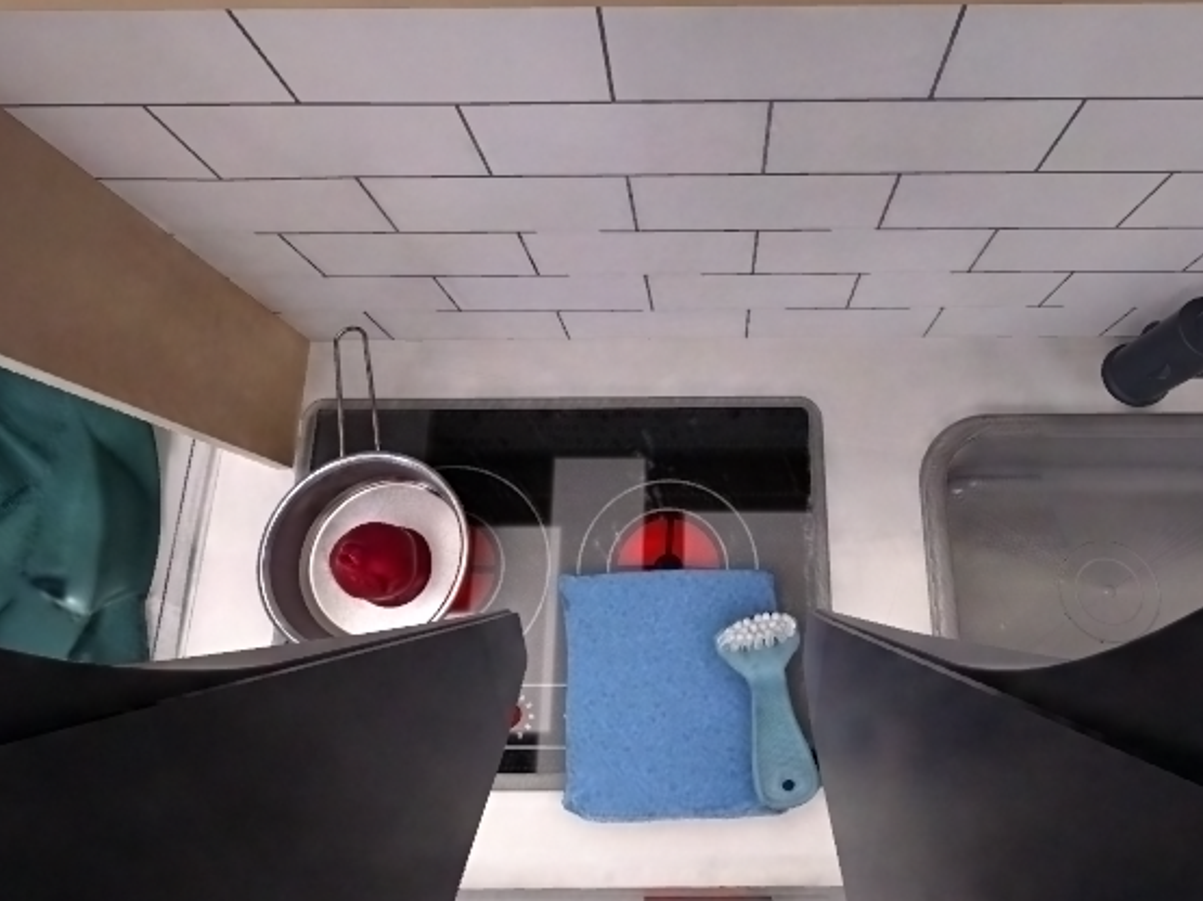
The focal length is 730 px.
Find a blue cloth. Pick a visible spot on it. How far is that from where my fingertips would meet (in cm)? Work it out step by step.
Where the fingertips would meet: pixel (664, 633), depth: about 11.6 cm
Blue cloth: pixel (660, 653), depth: about 35.7 cm
Forward = object depth - fingertip depth = 35.7 - 11.6 = 24.1 cm
Right of the fingertips: about -1.7 cm
Down from the fingertips: about 7.4 cm
Total distance = sqrt(forward^2 + right^2 + down^2) = sqrt(24.1^2 + (-1.7)^2 + 7.4^2) = 25.3 cm
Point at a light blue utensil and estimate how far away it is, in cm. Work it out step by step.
Pixel: (770, 733)
Opposite edges: (750, 612), (798, 805)
Size in the image = sqrt((798 - 750)^2 + (805 - 612)^2) = 199 px
Real size: about 8.8 cm
Depth = focal length * real size / size in the image = 730 * 8.8 / 199 = 32.3 cm
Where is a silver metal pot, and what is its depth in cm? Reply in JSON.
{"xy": [280, 568], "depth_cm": 35.3}
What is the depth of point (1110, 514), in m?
0.44
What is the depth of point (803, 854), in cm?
34.2
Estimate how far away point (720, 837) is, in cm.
34.4
